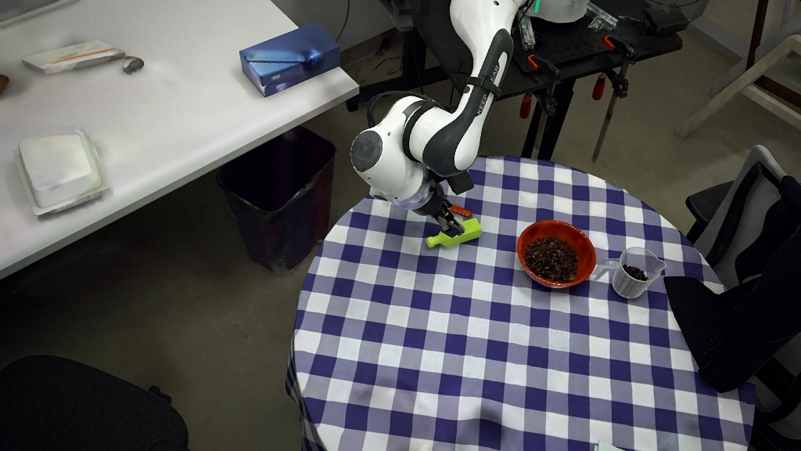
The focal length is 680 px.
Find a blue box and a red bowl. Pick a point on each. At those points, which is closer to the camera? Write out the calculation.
Blue box: at (305, 43), depth ≈ 172.7 cm
Red bowl: at (571, 232), depth ≈ 145.3 cm
Compare the depths: 145.3 < 172.7
Closer: red bowl
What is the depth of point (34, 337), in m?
2.088
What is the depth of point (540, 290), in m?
1.419
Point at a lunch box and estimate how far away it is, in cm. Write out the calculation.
Location: (41, 163)
Edge pixels: (47, 133), (74, 205)
Size in the image = √((74 − 47)² + (205 − 133)²) = 77 px
Physical size ≈ 17.5 cm
Distance = focal length × physical size ÷ size in the image = 680 × 17.5 ÷ 77 = 154.5 cm
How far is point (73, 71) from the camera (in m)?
1.718
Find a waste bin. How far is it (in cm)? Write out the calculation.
Location: (284, 182)
Edge pixels: (237, 228), (333, 178)
Size in the image = √((333 − 237)² + (228 − 178)²) = 108 px
Physical size ≈ 33.8 cm
Distance = focal length × physical size ÷ size in the image = 680 × 33.8 ÷ 108 = 212.8 cm
